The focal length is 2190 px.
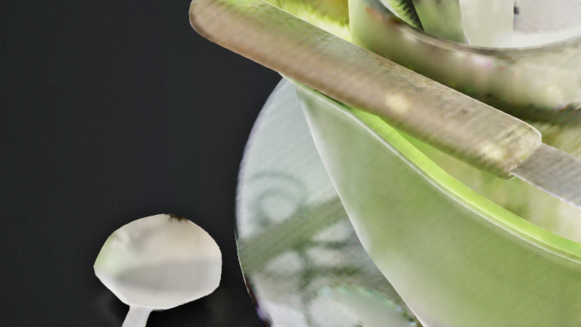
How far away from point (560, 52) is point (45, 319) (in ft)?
0.533

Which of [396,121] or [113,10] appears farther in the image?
[113,10]

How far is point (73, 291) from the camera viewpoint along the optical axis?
576 mm

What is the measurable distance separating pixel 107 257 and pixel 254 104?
0.074 meters

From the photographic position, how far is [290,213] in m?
0.565

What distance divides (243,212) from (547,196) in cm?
8.1

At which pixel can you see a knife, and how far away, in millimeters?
(521, 158), 471 millimeters

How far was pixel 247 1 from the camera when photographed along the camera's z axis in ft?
1.657

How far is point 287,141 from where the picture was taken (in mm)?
580

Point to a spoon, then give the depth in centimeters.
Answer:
(144,264), 57.8 centimeters

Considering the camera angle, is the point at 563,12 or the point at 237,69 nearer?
the point at 563,12

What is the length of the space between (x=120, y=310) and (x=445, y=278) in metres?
0.107

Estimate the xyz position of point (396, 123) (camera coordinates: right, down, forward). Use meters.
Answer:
(0.023, -0.009, 0.482)

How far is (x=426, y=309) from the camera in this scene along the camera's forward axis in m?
0.523

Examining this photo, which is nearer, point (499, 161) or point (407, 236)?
point (499, 161)

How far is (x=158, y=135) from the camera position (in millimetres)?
616

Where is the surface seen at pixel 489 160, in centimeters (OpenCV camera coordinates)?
(4.3, -0.1, 47.0)

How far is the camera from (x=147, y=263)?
57.8 centimetres

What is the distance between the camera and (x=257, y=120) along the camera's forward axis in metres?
0.581
